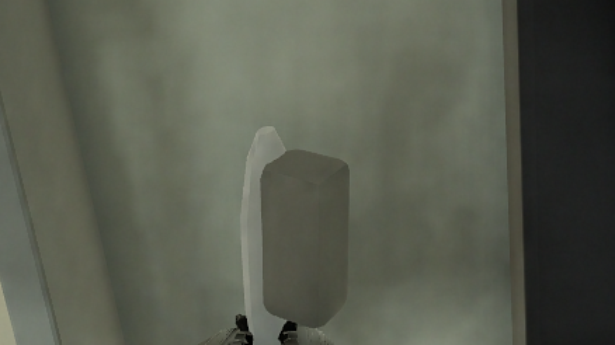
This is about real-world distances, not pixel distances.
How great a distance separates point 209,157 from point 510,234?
5.2 cm

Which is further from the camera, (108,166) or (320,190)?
(108,166)

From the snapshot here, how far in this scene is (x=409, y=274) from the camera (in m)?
0.179

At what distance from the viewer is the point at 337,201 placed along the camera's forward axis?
13.2cm

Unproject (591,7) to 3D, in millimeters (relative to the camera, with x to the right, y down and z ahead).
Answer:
(40, -23, 143)

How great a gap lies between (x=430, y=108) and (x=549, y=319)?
3.9 cm

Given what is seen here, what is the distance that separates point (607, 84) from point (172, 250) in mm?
77

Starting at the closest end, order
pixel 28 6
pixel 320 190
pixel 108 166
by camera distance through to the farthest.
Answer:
pixel 320 190 < pixel 28 6 < pixel 108 166

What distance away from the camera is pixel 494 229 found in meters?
0.175

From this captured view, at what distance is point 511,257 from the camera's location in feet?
0.564

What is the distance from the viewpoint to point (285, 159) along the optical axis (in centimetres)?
13.3

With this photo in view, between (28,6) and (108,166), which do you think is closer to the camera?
(28,6)

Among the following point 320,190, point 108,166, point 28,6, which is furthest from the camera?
point 108,166

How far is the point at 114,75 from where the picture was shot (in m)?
0.166

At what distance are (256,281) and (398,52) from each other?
0.047m

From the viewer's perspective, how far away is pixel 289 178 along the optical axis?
13.0cm

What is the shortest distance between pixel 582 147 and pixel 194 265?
69 mm

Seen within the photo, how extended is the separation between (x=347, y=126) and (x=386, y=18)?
1.9 centimetres

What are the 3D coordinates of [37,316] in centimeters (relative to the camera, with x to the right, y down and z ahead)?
(-3.8, 2.0, 14.4)

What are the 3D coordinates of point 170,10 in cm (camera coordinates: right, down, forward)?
(-2.1, -2.5, 16.2)

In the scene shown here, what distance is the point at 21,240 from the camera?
0.140 meters

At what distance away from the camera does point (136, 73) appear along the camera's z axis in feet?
0.545
